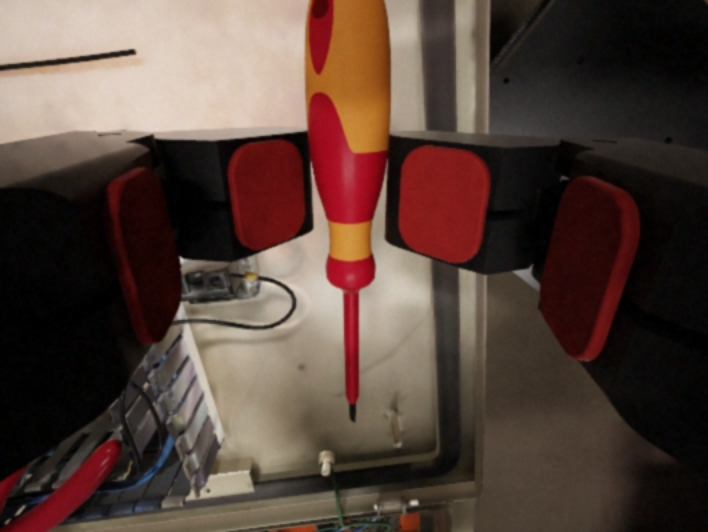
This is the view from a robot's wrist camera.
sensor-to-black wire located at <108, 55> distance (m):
0.175
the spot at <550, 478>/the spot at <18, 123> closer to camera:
spot at <18, 123>
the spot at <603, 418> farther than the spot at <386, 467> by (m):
1.144
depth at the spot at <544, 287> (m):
0.090
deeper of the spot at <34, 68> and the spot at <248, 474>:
spot at <248, 474>
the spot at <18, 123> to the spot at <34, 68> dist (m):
0.028
